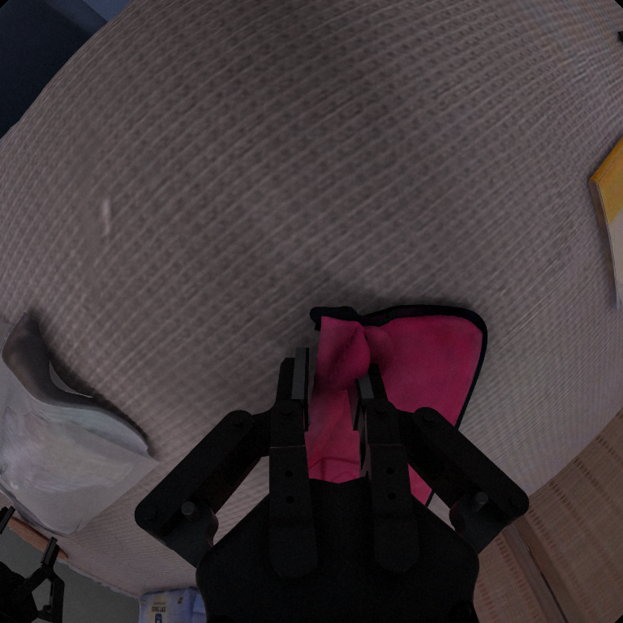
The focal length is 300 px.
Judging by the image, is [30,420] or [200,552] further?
[30,420]

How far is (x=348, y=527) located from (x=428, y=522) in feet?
0.081

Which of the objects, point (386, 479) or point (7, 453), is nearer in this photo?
point (386, 479)

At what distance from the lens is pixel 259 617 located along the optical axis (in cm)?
4.6

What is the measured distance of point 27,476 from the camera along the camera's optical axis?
5.41 inches

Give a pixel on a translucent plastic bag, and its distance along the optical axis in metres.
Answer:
[76, 505], 0.174 metres

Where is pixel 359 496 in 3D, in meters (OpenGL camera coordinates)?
(0.015, -0.057, -0.080)

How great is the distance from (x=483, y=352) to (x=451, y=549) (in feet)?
0.497

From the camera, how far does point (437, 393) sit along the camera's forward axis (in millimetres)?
178

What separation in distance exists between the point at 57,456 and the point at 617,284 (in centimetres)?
49.7

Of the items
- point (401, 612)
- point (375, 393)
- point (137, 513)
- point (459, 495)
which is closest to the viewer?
point (401, 612)

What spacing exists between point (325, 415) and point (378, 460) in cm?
7.1

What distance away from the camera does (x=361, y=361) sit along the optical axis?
12.4cm

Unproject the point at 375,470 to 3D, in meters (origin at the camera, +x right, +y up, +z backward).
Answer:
(0.020, -0.049, -0.082)

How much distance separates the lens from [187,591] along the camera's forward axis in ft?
1.062

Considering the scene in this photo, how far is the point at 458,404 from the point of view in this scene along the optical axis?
19.4 centimetres

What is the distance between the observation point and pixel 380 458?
0.281 ft

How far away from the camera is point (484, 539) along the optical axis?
65 millimetres
